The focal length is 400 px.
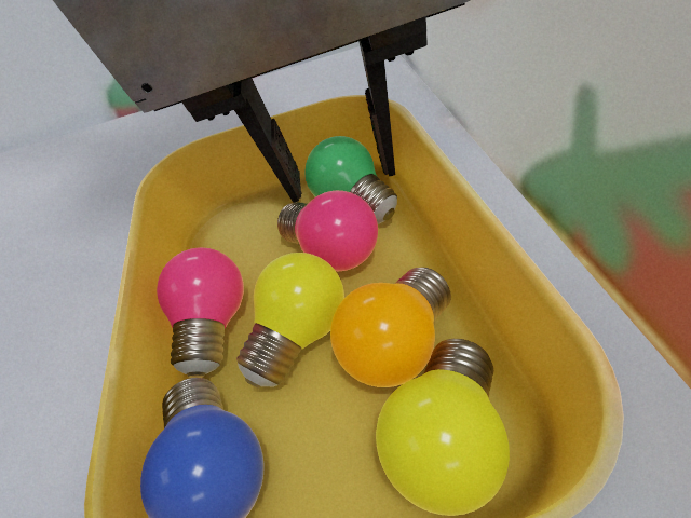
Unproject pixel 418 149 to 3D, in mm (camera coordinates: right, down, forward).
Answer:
(40, -60, 222)

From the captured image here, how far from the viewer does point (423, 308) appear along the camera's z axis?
162mm

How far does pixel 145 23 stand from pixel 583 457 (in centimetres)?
20.7

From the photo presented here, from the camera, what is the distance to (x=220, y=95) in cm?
17.7

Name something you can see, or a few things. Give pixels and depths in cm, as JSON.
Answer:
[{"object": "pink light bulb", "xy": [211, 299], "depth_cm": 18.5}, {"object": "yellow light bulb", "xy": [454, 419], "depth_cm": 12.3}, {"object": "orange light bulb", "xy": [375, 318], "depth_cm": 15.1}, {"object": "blue light bulb", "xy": [209, 477], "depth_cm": 12.5}]

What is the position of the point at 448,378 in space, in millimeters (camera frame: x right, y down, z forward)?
(35, 41, 140)

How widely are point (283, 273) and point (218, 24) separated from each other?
0.102 m

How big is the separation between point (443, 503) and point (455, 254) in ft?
0.401

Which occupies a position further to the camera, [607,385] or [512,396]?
[512,396]

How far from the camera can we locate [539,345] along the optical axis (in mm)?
154

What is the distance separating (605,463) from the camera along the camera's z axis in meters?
0.104

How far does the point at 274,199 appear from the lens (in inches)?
10.92

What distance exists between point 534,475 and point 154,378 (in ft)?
0.514

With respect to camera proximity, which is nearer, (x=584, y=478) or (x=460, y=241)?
(x=584, y=478)

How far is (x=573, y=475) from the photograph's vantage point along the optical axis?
11.8cm

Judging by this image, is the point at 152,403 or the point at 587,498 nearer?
the point at 587,498

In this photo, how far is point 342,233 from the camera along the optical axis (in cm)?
19.4

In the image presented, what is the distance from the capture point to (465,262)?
201 mm
